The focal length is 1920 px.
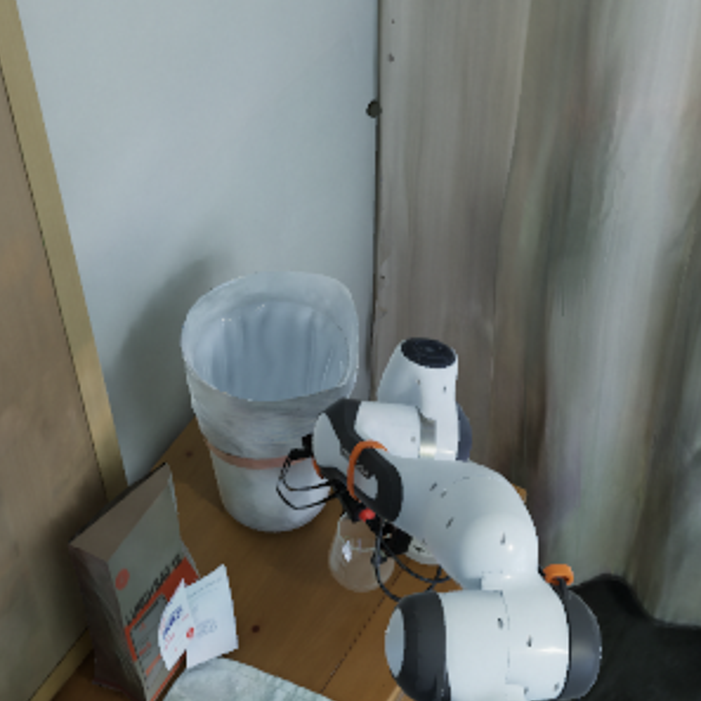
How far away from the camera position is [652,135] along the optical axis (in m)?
2.835

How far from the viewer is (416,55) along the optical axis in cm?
297.0

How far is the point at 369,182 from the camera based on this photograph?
3.196 metres

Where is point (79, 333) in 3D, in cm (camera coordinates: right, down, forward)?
(-32.2, -2.0, 229.1)

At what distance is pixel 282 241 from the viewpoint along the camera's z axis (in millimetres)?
2957

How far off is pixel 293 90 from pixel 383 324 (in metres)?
0.762

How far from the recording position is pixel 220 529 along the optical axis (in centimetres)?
271.6

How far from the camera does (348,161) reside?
10.084 feet

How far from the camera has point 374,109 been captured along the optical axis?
3056mm

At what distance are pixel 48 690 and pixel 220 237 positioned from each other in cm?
67.7

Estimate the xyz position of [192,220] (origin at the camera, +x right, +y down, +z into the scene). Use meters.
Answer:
(-0.217, -0.179, 2.642)

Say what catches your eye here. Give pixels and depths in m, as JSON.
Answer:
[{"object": "white paper slip", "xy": [223, 640], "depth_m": 2.573}, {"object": "paper bag", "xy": [149, 598], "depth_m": 2.434}]

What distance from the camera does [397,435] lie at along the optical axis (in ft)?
7.337
